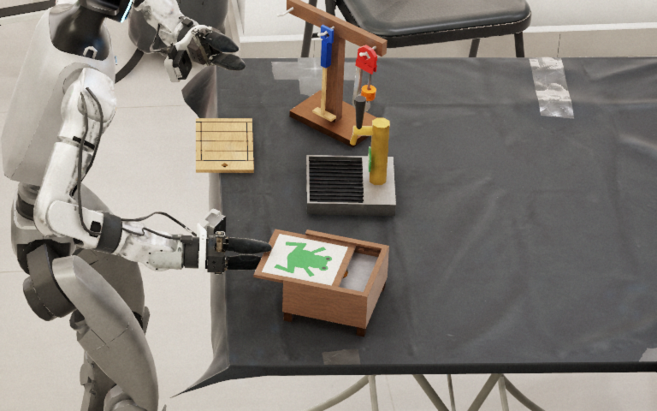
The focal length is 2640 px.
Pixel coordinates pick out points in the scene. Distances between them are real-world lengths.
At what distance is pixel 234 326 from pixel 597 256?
2.168ft

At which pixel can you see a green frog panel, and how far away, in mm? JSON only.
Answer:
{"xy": [298, 254], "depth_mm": 4425}

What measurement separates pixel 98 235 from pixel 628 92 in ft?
3.864

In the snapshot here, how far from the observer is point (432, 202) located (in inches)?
184.74

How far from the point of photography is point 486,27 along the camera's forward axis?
578.2 centimetres

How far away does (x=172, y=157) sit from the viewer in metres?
6.070

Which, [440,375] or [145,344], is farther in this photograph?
[440,375]

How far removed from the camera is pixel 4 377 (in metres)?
5.422

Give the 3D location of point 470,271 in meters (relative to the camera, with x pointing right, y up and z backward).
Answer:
(0.245, -0.114, -4.538)

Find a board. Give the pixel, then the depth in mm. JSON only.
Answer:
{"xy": [234, 145], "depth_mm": 4795}

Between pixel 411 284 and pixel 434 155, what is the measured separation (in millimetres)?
382

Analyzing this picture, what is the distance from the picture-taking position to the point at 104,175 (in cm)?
600.1

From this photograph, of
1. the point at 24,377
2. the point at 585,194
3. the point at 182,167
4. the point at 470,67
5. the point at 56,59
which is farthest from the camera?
the point at 182,167

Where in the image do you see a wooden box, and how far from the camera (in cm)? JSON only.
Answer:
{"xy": [356, 287], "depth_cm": 438.3}

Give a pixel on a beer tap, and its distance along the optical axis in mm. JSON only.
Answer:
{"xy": [384, 177], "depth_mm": 4682}

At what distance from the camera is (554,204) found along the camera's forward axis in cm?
470.1

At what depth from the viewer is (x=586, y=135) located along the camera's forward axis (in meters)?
4.873

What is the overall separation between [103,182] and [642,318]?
186.1 centimetres

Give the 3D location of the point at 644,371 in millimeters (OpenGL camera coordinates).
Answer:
(524, -274, -4374)

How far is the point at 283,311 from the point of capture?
4399mm

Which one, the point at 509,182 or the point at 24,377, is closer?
the point at 509,182
